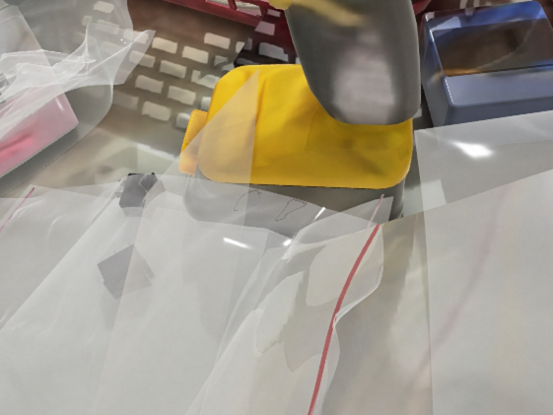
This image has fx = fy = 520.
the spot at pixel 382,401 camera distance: 15.1 cm
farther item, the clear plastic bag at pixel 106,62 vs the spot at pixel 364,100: the clear plastic bag at pixel 106,62
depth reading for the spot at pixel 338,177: 19.8 cm
